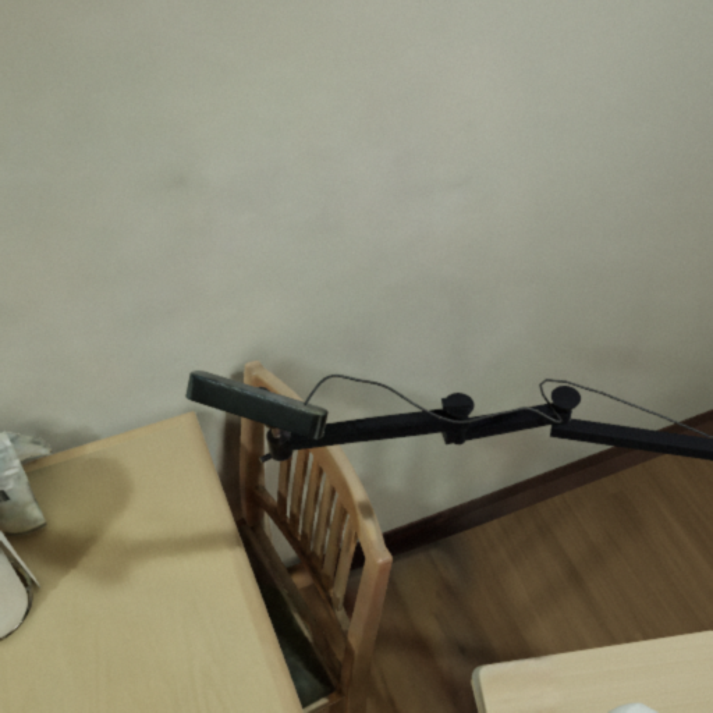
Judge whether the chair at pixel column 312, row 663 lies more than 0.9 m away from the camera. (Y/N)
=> Y
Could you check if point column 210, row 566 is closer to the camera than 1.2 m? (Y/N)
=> N
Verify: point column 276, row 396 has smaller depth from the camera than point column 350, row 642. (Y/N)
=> Y
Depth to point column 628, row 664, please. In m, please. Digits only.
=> 1.53
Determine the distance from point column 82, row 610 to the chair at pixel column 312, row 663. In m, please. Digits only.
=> 0.48
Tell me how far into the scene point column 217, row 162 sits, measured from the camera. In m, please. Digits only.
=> 1.53
